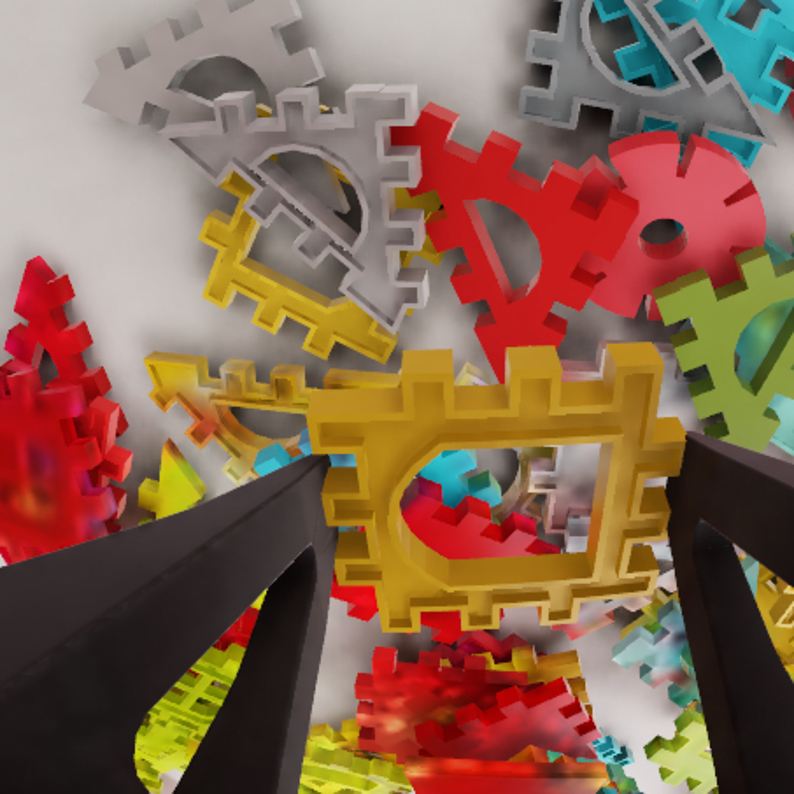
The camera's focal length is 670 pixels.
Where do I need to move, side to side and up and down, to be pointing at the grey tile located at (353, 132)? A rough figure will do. left: 3 centimetres, up: 5 centimetres
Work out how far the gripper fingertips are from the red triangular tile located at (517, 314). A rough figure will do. roughly 5 centimetres
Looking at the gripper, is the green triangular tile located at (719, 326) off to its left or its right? right
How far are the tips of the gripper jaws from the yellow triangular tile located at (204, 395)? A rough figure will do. roughly 9 centimetres
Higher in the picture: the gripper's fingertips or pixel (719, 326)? pixel (719, 326)
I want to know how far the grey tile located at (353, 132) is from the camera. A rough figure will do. roughly 12 centimetres
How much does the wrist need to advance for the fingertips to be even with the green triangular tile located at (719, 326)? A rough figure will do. roughly 4 centimetres
